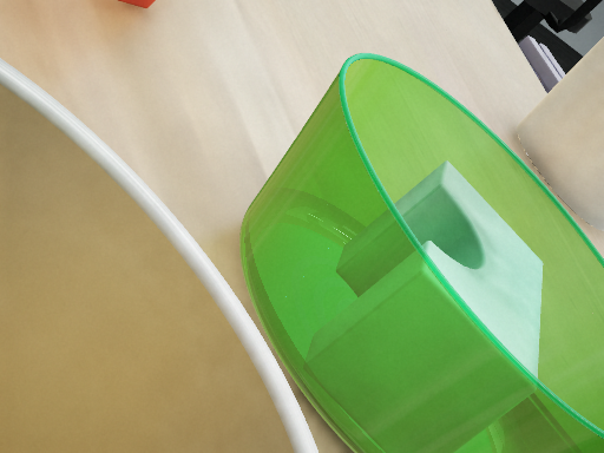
The distance between the camera and the point at (63,378) comes out to 17.5 cm.
Between the point at (551,152) and the point at (69,20), the one more in the foreground is the point at (69,20).
Judging by eye, the point at (202,43) is 47.5 cm from the camera.
The nearer to the camera, of the point at (118,340) and the point at (81,103), is the point at (118,340).
The camera sees the point at (467,271) at a depth of 38.6 cm.
